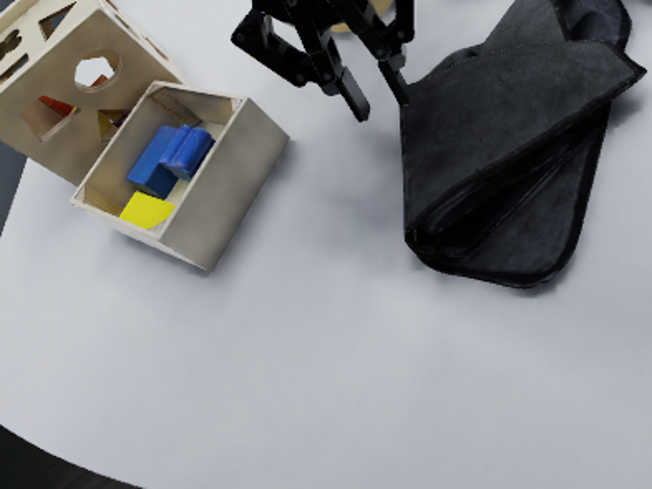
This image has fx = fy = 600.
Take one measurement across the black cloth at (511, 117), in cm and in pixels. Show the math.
True size ≈ 14.6 cm
Edges: (419, 80), (600, 153)
Size in the image = √((600 − 419)² + (153 − 80)²) = 195 px
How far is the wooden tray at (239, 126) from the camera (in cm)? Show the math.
True size ≈ 13.5 cm
Edges: (138, 240), (224, 92)
Size in the image = √((224 − 138)² + (240 − 92)²) = 171 px
Distance = focal length × true size / size in the image = 600 × 13.5 / 171 = 47.4 cm
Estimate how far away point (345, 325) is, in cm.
40.5
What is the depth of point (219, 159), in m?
0.469
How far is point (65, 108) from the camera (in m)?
0.625
